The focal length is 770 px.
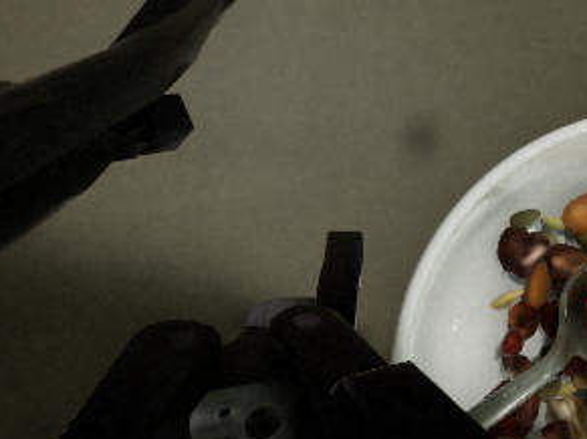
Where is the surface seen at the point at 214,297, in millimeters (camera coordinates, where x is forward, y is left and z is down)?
(286, 28, 28)

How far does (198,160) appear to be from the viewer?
0.29m

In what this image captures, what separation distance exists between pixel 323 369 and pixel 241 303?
178 mm

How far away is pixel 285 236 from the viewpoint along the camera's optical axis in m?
0.28

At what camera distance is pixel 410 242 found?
28.3cm

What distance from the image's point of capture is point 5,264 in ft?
0.95

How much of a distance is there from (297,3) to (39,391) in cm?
17.0

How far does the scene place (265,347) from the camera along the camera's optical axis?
0.418 feet

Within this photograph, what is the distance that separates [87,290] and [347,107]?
116 millimetres

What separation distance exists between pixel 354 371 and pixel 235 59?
0.657ft

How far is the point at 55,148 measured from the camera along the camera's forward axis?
0.04 metres

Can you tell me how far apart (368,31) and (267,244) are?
0.09 meters

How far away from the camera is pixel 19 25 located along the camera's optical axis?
0.29m

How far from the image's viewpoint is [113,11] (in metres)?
0.29

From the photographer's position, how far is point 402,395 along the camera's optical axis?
98 mm

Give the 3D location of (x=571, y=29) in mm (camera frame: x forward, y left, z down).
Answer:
(284, -108, -74)

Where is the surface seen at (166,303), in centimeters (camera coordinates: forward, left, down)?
(28.6, 4.5, 3.0)

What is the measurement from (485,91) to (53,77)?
0.26 metres
